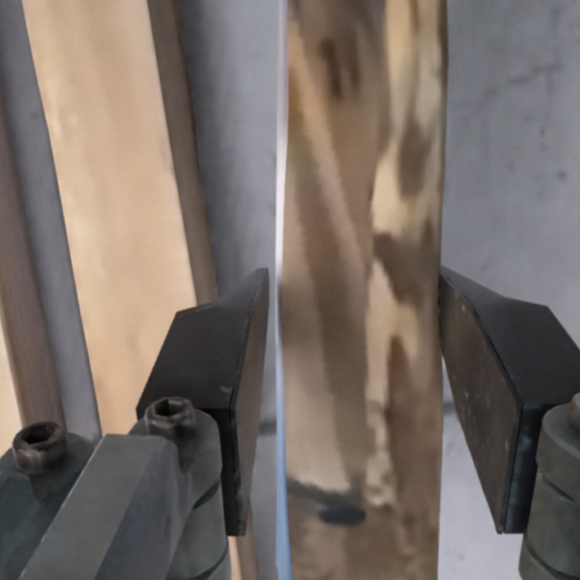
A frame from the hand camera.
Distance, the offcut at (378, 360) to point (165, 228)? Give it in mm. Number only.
73
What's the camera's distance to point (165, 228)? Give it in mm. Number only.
167
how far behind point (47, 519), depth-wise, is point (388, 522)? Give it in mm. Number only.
66
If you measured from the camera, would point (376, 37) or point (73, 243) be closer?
point (376, 37)
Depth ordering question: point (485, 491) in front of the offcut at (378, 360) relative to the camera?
Yep
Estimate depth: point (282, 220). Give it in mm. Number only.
119
